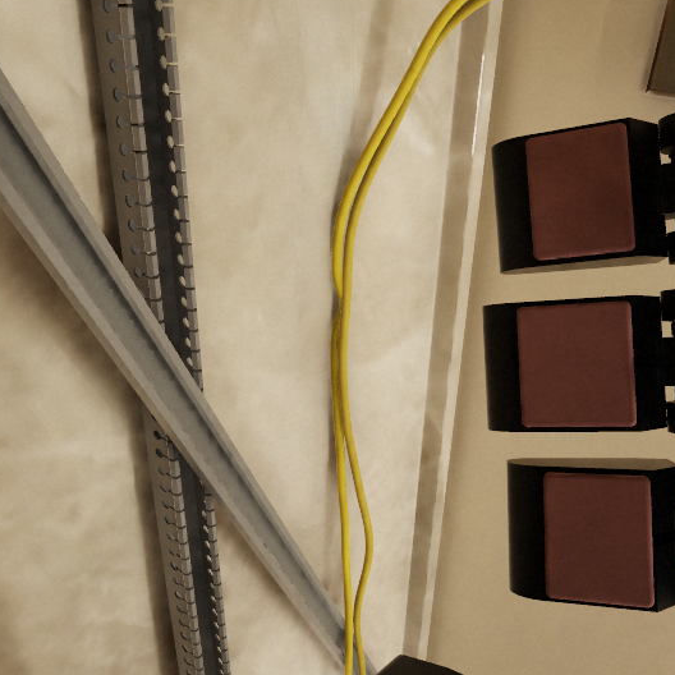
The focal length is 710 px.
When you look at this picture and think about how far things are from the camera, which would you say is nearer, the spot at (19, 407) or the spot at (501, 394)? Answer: The spot at (501, 394).
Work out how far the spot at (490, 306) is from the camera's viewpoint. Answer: 14.7 cm.
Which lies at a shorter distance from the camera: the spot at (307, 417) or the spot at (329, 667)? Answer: The spot at (307, 417).
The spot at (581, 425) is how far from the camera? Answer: 13.6 cm.
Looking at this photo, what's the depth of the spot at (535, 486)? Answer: 14.0 cm.
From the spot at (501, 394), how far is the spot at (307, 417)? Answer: 34.4 cm.
